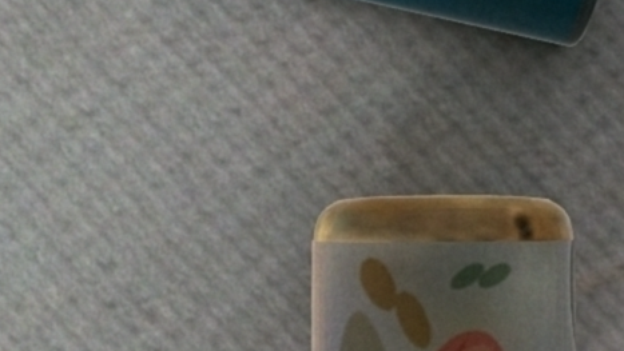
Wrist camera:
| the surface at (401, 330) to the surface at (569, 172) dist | 0.12m |
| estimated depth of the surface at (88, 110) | 0.24m |
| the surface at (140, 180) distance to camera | 0.24m |
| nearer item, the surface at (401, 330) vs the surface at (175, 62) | The surface at (401, 330) |
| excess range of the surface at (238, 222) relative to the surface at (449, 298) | 0.11m |
